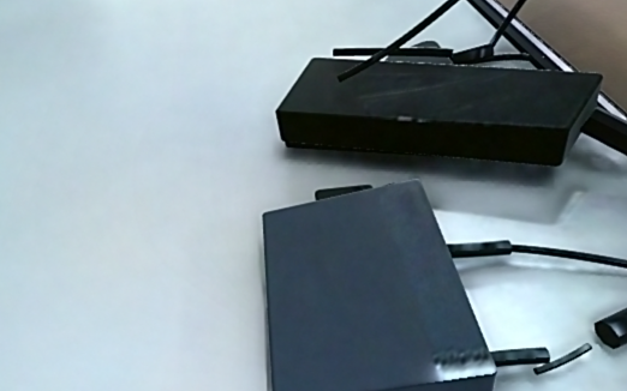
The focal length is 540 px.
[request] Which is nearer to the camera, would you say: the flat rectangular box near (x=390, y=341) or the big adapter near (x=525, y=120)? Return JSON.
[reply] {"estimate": "flat rectangular box"}
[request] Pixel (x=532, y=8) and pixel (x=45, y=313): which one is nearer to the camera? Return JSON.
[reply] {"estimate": "pixel (x=45, y=313)"}
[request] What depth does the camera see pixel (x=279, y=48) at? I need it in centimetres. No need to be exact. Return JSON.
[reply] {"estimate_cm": 62}
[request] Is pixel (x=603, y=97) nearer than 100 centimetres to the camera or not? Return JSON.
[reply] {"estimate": true}
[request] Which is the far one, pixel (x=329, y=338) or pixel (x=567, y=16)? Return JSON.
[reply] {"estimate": "pixel (x=567, y=16)"}
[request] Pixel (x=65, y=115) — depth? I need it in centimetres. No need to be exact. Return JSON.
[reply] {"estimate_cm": 59}
